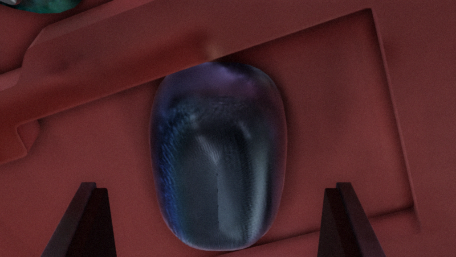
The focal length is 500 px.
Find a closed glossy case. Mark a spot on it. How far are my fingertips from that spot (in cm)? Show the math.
Where the fingertips would meet: pixel (216, 224), depth: about 12.6 cm
Closed glossy case: pixel (242, 137), depth: about 12.7 cm
Forward = object depth - fingertip depth = 12.7 - 12.6 = 0.1 cm
Right of the fingertips: about 0.7 cm
Down from the fingertips: about -2.2 cm
Distance = sqrt(forward^2 + right^2 + down^2) = sqrt(0.1^2 + 0.7^2 + (-2.2)^2) = 2.3 cm
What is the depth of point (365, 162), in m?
0.157
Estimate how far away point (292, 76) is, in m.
0.138
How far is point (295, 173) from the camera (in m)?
0.160
